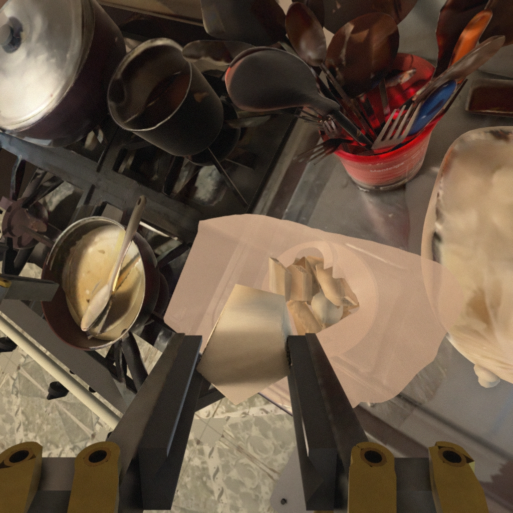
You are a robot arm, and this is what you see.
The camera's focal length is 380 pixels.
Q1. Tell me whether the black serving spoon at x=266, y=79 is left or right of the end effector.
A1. right

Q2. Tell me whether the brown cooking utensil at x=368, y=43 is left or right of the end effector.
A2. right

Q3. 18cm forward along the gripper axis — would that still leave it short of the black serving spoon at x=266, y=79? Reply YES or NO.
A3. NO

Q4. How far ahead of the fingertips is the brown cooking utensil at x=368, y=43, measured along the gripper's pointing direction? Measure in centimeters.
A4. 20.1cm

